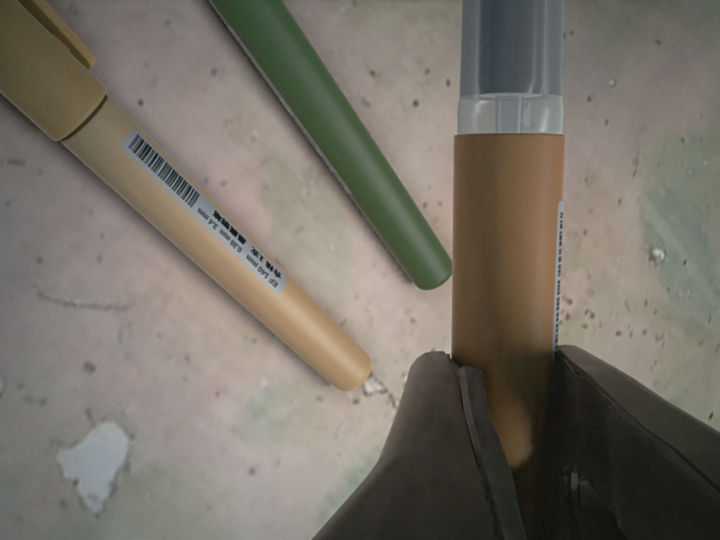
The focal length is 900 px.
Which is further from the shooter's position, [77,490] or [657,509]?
[77,490]

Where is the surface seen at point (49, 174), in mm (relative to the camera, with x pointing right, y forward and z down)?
(-56, 163, -17)

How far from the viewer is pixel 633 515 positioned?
0.072m

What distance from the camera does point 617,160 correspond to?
243 mm

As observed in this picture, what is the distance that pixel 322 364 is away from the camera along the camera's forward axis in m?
0.189

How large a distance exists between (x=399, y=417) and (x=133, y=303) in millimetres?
107

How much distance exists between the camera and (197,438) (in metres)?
0.183

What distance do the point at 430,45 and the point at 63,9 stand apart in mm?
83

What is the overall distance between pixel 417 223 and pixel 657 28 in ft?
0.335

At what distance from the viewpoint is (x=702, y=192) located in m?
0.264

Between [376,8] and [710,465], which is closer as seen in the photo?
[710,465]

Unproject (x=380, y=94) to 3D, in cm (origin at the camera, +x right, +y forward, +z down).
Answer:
(0.5, 20.0, -3.9)

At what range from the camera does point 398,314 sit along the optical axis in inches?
8.18

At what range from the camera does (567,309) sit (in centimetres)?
23.8

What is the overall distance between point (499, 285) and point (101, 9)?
10.7cm

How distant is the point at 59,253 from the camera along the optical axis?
0.542 ft

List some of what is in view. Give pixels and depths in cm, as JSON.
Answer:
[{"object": "green pen", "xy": [418, 252], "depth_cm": 19.8}, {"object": "tan pen cap", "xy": [45, 92], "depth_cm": 15.0}]

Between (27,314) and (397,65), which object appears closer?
(27,314)
